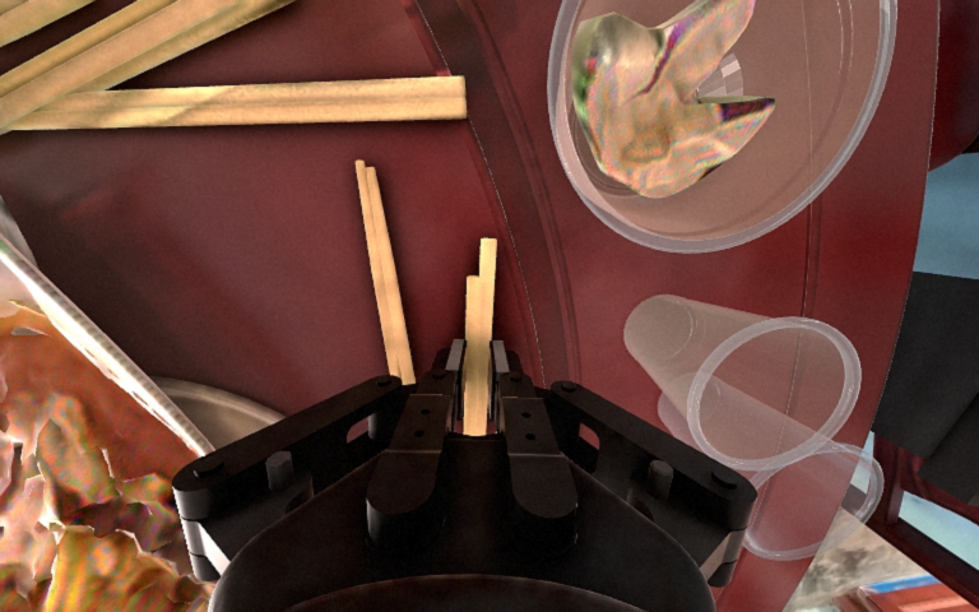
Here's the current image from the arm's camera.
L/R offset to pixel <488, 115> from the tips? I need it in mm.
right by 6 mm

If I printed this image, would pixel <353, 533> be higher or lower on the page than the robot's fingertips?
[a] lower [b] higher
a

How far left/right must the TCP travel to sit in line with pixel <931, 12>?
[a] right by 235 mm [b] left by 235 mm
a

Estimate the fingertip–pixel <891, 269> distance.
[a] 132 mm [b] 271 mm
b

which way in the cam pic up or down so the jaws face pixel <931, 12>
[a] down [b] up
b

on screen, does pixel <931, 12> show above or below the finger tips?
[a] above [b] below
a

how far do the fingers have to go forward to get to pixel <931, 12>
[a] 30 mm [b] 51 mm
b

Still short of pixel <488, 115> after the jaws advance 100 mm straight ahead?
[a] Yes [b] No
b

